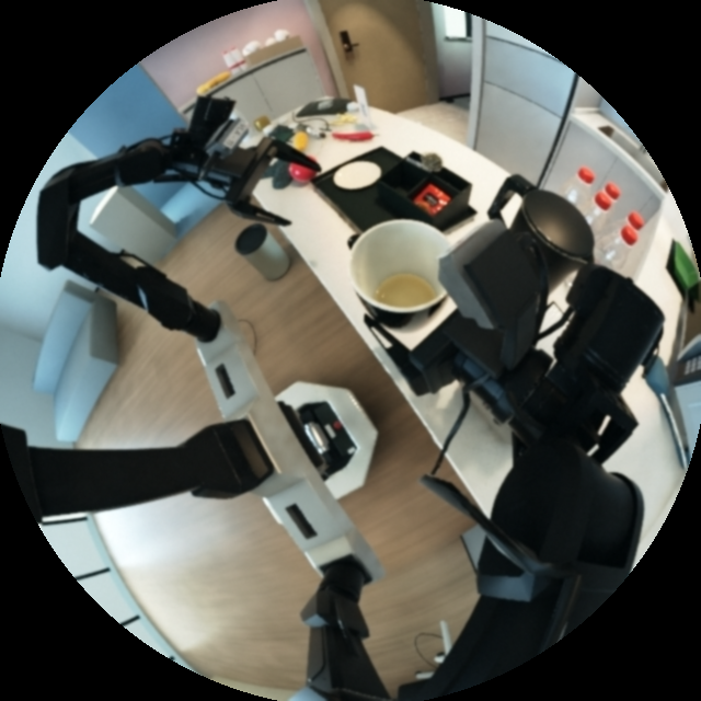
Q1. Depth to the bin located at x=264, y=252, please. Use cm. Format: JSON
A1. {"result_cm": 120.5}

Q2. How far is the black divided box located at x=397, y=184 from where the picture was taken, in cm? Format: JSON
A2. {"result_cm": 46.7}

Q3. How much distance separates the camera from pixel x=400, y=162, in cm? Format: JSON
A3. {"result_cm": 41.2}

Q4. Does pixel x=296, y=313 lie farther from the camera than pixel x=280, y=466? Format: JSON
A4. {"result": true}

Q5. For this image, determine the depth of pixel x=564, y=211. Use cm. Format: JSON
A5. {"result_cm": 20.9}

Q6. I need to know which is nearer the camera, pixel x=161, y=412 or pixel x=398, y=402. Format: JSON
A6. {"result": "pixel x=398, y=402"}

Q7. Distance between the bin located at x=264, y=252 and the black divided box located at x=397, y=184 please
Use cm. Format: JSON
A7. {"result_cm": 94.5}

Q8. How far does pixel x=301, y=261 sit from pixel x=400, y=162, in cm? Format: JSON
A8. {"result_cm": 112.5}

